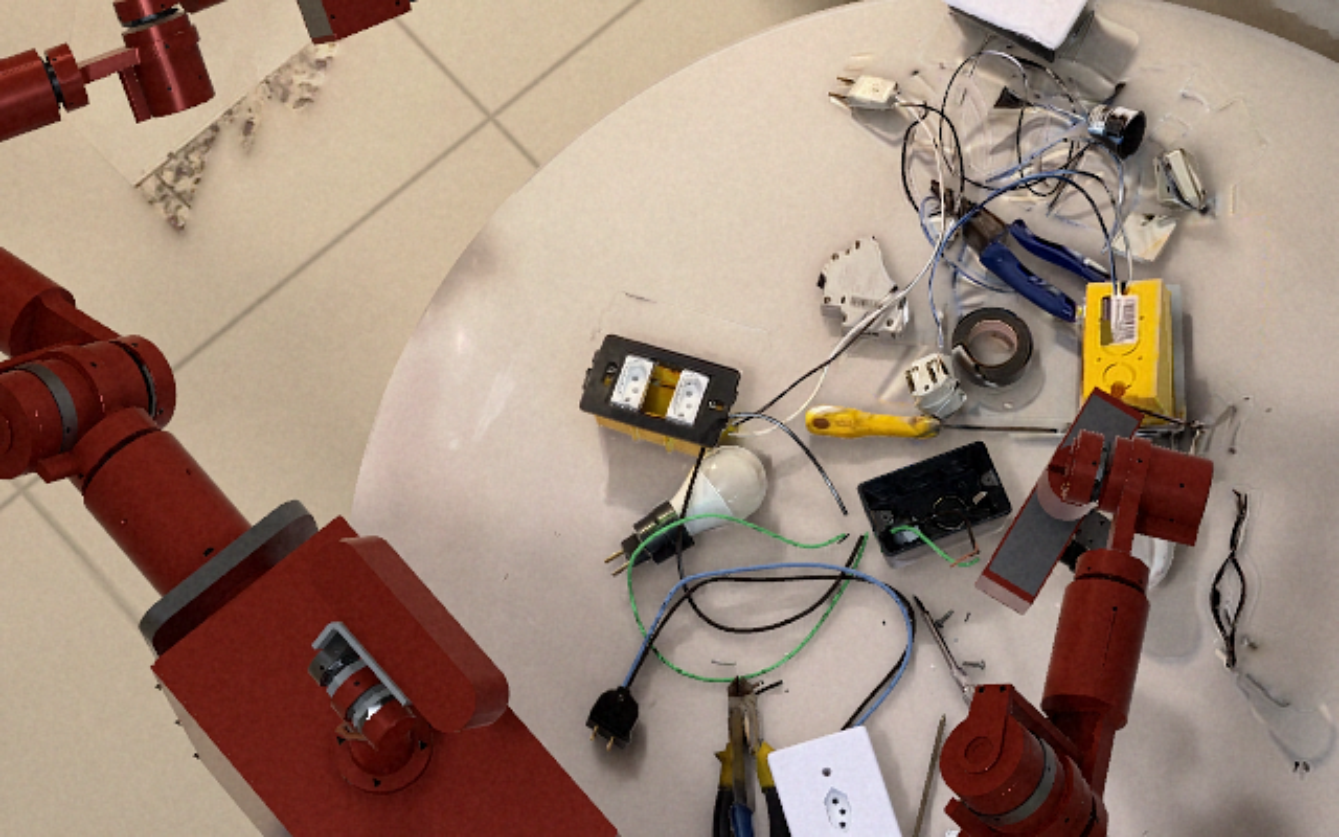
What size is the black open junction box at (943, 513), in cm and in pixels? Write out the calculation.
True span ≈ 11.3 cm
Edge pixels: (877, 538), (1006, 491)
Span in the image = √((1006 − 877)² + (538 − 491)²) = 137 px
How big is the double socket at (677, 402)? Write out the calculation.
True span ≈ 12.0 cm
Edge pixels: (586, 377), (730, 418)
Span in the image = √((730 − 586)² + (418 − 377)²) = 150 px
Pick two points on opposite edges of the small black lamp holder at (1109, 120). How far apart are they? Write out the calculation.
True span ≈ 4.8 cm
Edge pixels: (1087, 124), (1142, 138)
Span in the image = √((1142 − 1087)² + (138 − 124)²) = 57 px
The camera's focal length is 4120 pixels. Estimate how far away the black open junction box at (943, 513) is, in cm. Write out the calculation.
Distance = focal length × true span / span in the image = 4120 × 11.3 / 137 = 339.8 cm
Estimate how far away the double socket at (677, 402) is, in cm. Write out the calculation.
Distance = focal length × true span / span in the image = 4120 × 12.0 / 150 = 329.6 cm
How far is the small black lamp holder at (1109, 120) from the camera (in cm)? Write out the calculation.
Distance = focal length × true span / span in the image = 4120 × 4.8 / 57 = 346.9 cm
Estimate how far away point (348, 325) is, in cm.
421.5
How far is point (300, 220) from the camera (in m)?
4.264
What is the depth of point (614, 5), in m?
4.336
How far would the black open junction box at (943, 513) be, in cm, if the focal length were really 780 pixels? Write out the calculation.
Distance = focal length × true span / span in the image = 780 × 11.3 / 137 = 64.3 cm
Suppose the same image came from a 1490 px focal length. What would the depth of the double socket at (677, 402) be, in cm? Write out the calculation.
Distance = focal length × true span / span in the image = 1490 × 12.0 / 150 = 119.2 cm
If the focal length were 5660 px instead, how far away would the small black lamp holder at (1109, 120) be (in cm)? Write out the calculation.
Distance = focal length × true span / span in the image = 5660 × 4.8 / 57 = 476.6 cm
